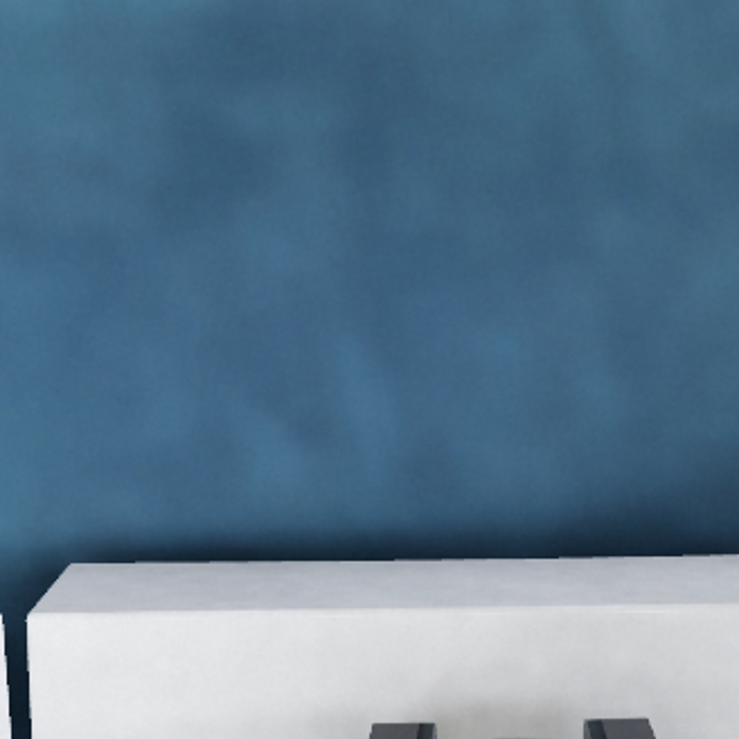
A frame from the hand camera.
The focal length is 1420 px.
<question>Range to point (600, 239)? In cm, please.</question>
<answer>About 17.7 centimeters.</answer>
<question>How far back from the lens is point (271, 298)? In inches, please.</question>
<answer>Its depth is about 7.1 inches.</answer>
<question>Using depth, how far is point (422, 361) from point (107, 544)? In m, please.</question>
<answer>It comes to 0.047 meters.</answer>
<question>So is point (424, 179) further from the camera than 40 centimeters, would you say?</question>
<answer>No.</answer>
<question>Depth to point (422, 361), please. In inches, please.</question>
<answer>Maybe 7.1 inches.</answer>
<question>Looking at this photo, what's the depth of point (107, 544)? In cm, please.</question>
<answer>Roughly 18.6 centimeters.</answer>
